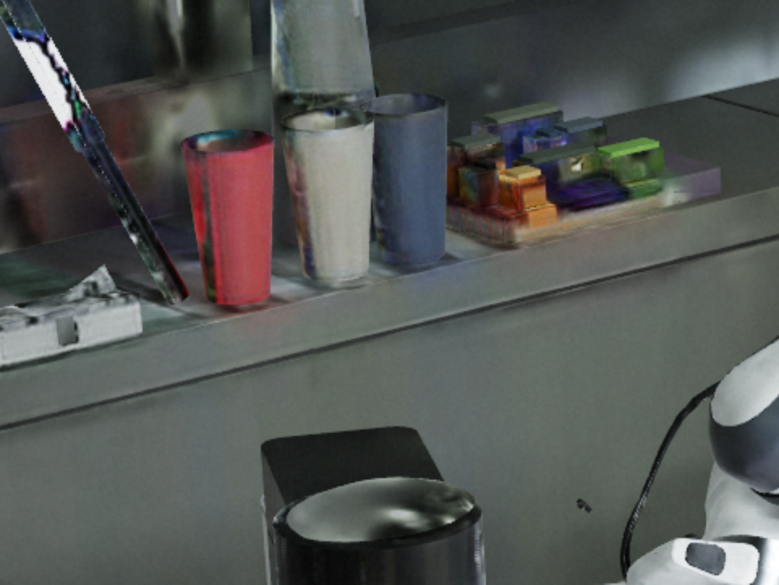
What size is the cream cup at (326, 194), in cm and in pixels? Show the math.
True size ~ 16.2 cm
Edge pixels: (326, 108), (326, 281)
Apparent size = 281 - 108 = 173 px
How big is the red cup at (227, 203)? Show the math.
True size ~ 16.1 cm
Edge pixels: (227, 129), (227, 304)
Apparent size = 304 - 129 = 175 px
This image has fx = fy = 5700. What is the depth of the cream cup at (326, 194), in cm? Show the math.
Depth = focal length * true size / apparent size = 5700 * 16.2 / 173 = 533.8 cm
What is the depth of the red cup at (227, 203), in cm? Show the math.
Depth = focal length * true size / apparent size = 5700 * 16.1 / 175 = 524.4 cm
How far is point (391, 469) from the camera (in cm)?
393.1
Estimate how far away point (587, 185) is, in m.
5.439
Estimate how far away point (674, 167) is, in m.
5.491
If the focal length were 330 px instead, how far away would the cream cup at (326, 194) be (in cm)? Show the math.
Depth = focal length * true size / apparent size = 330 * 16.2 / 173 = 30.9 cm
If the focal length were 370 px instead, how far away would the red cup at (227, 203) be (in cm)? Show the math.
Depth = focal length * true size / apparent size = 370 * 16.1 / 175 = 34.0 cm
